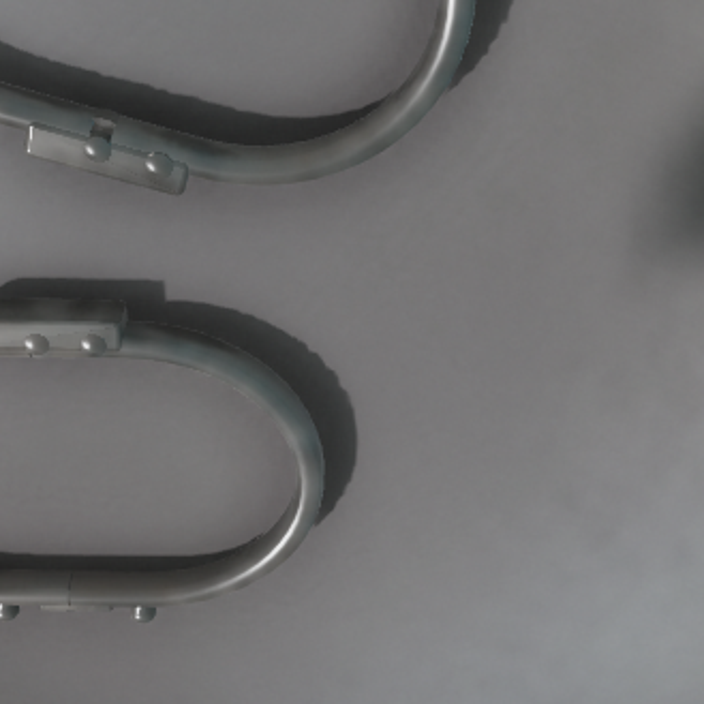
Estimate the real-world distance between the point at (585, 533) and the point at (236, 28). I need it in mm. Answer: Approximately 76 mm.
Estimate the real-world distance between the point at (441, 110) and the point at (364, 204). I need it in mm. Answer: Approximately 13 mm.
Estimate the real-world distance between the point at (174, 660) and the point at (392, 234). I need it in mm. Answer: Approximately 69 mm.
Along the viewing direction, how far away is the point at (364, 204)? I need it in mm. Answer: Approximately 129 mm.
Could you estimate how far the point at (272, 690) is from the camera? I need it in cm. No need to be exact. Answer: Approximately 17 cm.
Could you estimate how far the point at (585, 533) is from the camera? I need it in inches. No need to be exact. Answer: Approximately 6 in.
